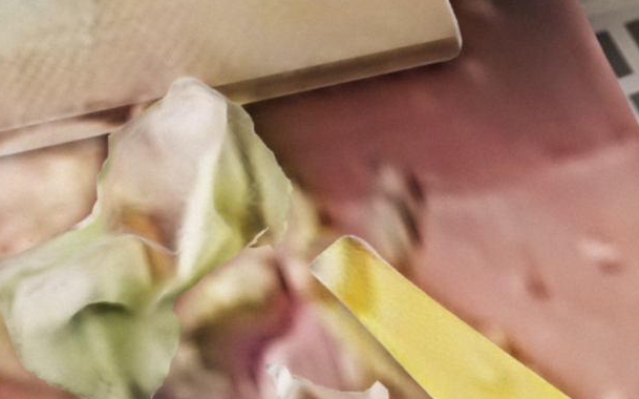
Prompt: I'd like the distance from the camera to pixel (277, 43). Give it in millimeters. Don't use digits.
Response: six hundred thirty-nine millimetres

Prompt: I'd like the distance from the camera to the yellow strip located at (455, 351). Give it in millimeters. Don't use digits.
Response: five hundred ninety-three millimetres

Prompt: I'd like the distance from the camera to pixel (399, 246). Give it in millimeters. Don't use digits.
Response: six hundred twenty-one millimetres

